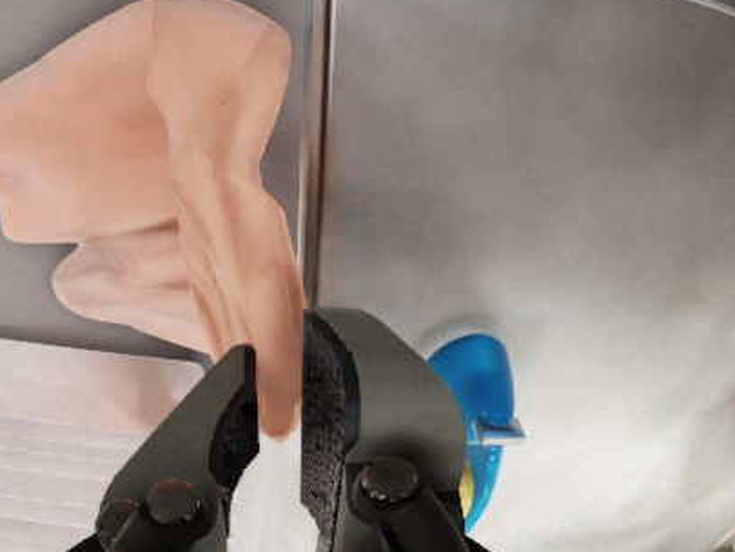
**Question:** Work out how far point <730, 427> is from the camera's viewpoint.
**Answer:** Approx. 15.6 in

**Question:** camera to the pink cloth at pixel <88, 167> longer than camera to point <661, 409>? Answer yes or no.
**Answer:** No

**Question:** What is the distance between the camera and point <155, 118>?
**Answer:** Approx. 6.6 in

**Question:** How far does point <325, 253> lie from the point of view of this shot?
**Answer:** Approx. 8.9 in

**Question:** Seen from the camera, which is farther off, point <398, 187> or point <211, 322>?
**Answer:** Point <398, 187>

